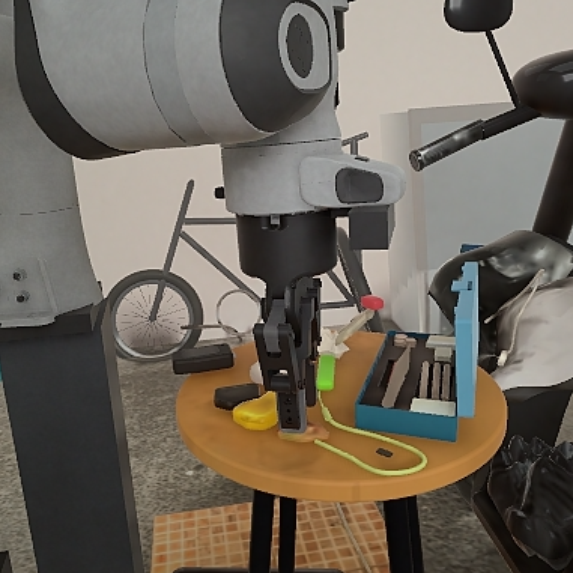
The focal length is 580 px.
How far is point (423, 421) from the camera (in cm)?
46.7
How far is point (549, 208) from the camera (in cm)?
112.8
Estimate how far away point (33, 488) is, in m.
0.837
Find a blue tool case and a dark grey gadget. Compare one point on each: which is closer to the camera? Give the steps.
Blue tool case: pixel (378, 382), depth ~ 53.4 cm
Dark grey gadget: pixel (190, 357), depth ~ 62.0 cm
Compare the depths: 53.4 < 62.0
Answer: blue tool case
